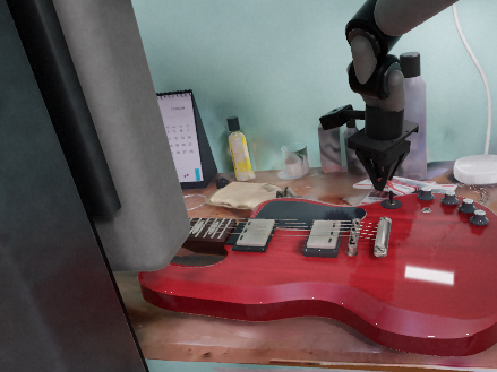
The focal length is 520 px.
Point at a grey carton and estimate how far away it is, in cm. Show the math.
Position in the image: (333, 156)
Edges: (319, 148), (341, 147)
Apparent size = √((341 - 319)² + (148 - 147)²) = 22 px
Physical size ≈ 4.3 cm
Depth = focal length × physical size / apparent size = 520 × 4.3 / 22 = 101.6 cm
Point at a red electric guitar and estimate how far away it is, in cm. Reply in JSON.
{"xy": [455, 254], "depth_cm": 64.0}
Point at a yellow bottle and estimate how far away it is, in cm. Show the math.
Position in the image: (238, 162)
Edges: (235, 132), (245, 180)
Apparent size = √((245 - 235)² + (180 - 132)²) = 49 px
Physical size ≈ 9.7 cm
Depth = focal length × physical size / apparent size = 520 × 9.7 / 49 = 102.9 cm
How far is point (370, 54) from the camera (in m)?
0.656
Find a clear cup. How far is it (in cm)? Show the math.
Position in the image: (300, 155)
Edges: (284, 161), (307, 158)
Apparent size = √((307 - 284)² + (161 - 158)²) = 23 px
Physical size ≈ 4.6 cm
Depth = focal length × physical size / apparent size = 520 × 4.6 / 23 = 104.0 cm
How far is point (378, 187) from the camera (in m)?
0.838
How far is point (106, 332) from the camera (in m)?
0.478
